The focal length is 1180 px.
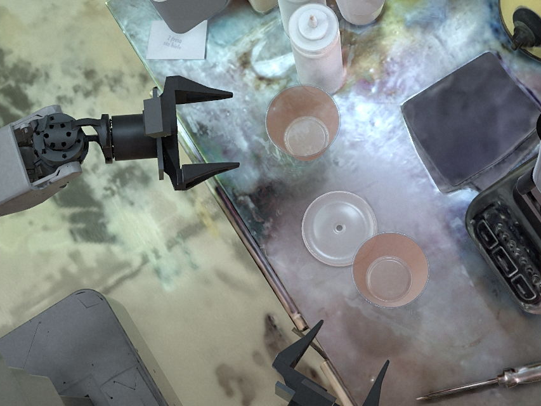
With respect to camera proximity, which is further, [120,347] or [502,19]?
[120,347]

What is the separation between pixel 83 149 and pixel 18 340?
0.96m

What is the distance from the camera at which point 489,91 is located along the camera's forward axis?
1.54 metres

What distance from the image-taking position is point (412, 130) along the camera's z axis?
1.55 metres

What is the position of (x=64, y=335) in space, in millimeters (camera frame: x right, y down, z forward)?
(-408, 263, 2325)

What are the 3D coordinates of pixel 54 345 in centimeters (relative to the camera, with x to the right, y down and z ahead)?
(-42.8, 28.2, 232.3)

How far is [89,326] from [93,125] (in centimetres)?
96.3

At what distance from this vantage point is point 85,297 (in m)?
2.34

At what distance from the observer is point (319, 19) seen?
137.4 centimetres

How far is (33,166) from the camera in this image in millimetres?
1505

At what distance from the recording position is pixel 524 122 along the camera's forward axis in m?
1.53

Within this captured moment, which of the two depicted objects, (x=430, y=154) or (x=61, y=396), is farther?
(x=61, y=396)

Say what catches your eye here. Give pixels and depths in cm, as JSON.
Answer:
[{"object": "white paper note", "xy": [160, 39], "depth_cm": 160.4}, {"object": "grey folded cloth", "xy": [474, 121], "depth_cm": 153.6}, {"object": "white lid", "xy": [323, 224], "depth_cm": 153.3}, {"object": "translucent orange cup", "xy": [384, 262], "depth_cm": 152.4}]

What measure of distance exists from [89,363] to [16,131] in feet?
3.02

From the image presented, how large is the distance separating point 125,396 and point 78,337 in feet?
0.49

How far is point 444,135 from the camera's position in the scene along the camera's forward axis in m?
1.54

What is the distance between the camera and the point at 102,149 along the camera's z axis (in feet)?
4.93

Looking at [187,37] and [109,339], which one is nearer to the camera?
[187,37]
